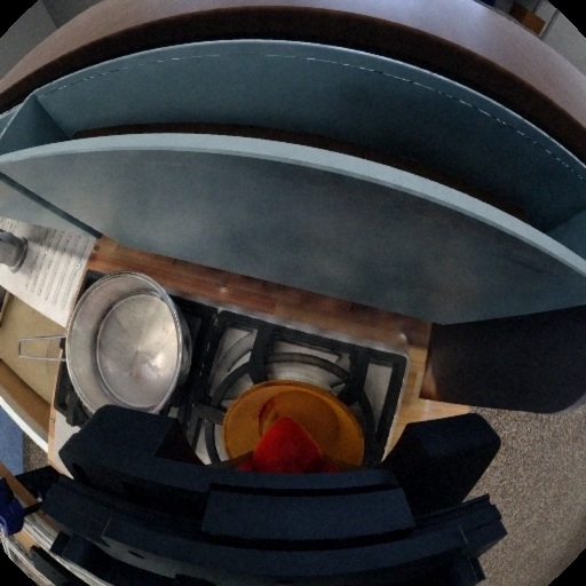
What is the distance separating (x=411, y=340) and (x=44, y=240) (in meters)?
0.416

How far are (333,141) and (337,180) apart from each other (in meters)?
0.043

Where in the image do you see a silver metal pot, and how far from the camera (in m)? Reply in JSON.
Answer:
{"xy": [131, 311], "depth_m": 0.170}

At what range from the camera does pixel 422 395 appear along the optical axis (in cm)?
18.0

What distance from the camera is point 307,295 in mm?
206

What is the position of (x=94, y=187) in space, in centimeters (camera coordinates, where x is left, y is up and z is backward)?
(6.9, 3.7, -7.0)

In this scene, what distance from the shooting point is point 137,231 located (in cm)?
11.7

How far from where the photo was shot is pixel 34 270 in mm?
215

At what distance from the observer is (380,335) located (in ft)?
0.649

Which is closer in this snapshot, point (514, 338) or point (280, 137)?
point (280, 137)

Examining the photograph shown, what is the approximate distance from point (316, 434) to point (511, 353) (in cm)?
11.8

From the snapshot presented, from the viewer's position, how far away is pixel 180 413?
6.37 inches

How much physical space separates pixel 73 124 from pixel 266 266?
0.406 ft

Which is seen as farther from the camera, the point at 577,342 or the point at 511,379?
the point at 511,379

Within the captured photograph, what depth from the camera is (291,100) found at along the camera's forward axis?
6.5cm

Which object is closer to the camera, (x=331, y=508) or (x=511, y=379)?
(x=331, y=508)

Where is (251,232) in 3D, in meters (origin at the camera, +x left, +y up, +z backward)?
(0.014, 0.020, -0.086)

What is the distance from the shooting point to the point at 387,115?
0.061 meters
